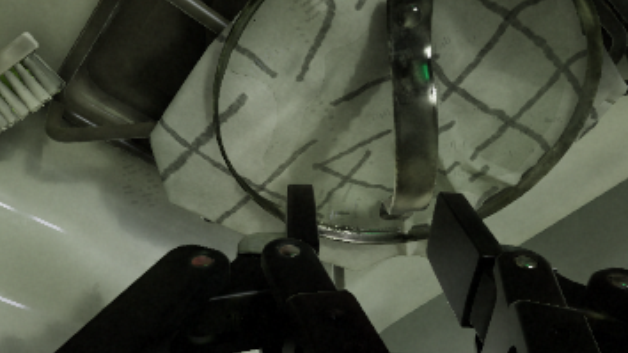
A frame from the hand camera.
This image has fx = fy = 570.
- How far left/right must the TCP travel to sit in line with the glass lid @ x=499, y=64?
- Right by 62 mm
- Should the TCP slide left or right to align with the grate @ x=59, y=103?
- Left
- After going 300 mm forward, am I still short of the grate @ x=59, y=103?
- No
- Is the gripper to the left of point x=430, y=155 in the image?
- Yes
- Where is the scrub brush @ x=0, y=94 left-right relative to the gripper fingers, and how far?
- Left by 156 mm
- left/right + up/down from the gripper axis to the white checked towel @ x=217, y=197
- Left by 58 mm, then down by 43 mm
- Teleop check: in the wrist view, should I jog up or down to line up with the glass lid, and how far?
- Up by 30 mm
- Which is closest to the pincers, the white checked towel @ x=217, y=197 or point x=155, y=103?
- The white checked towel @ x=217, y=197
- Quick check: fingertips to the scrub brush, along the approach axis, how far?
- 113 mm
